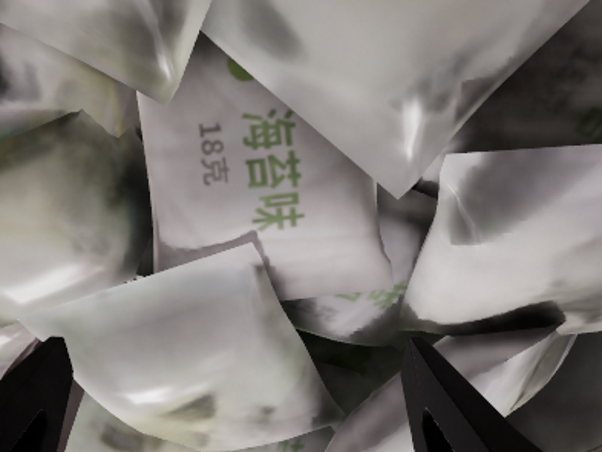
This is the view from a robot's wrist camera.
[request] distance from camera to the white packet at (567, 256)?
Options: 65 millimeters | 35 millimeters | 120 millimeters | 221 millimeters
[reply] 120 millimeters
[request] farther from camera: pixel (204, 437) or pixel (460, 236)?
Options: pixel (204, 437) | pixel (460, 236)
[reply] pixel (204, 437)
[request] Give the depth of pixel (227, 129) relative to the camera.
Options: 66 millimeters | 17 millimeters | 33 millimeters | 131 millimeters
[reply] 131 millimeters
